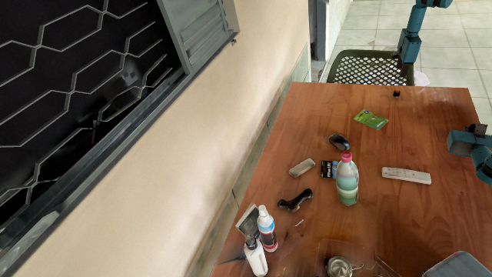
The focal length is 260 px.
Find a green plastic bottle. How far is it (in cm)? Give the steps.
Position in the image: (350, 173)
Edge pixels: (336, 183), (358, 182)
Size in the image = sqrt((358 - 336)^2 + (183 - 182)^2) = 22 px
Actual size ≈ 6.4 cm
Distance from the camera = focal length * actual size / size in the image = 260 * 6.4 / 22 = 75.6 cm
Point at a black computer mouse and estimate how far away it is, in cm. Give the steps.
Position in the image: (342, 142)
Edge pixels: (332, 135), (346, 149)
Size in the image = sqrt((346 - 332)^2 + (149 - 135)^2) = 20 px
Actual size ≈ 8.3 cm
Distance from the camera = focal length * actual size / size in the image = 260 * 8.3 / 20 = 107.9 cm
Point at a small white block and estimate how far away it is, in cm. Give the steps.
Position in the image: (300, 169)
Edge pixels: (291, 174), (313, 160)
Size in the image = sqrt((313 - 291)^2 + (174 - 160)^2) = 26 px
Actual size ≈ 10.5 cm
Distance from the camera = focal length * actual size / size in the image = 260 * 10.5 / 26 = 105.0 cm
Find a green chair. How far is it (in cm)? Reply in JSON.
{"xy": [352, 51], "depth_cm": 148.7}
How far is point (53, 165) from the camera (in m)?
0.61
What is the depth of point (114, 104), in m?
0.72
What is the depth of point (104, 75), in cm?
69.2
